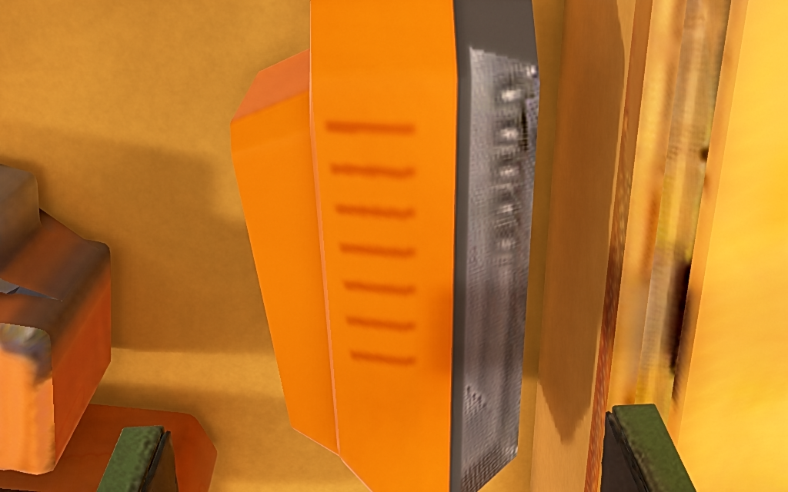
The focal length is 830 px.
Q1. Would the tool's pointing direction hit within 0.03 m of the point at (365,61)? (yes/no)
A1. no

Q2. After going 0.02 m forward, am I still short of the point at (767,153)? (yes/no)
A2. yes

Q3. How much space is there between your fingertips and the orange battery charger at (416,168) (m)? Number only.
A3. 0.057

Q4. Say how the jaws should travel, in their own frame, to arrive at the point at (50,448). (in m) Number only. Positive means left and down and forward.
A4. [+0.095, +0.053, +0.064]

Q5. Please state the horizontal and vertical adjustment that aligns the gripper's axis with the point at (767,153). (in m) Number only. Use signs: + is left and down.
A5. [-0.085, -0.040]

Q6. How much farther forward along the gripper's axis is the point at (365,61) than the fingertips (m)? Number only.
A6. 0.047

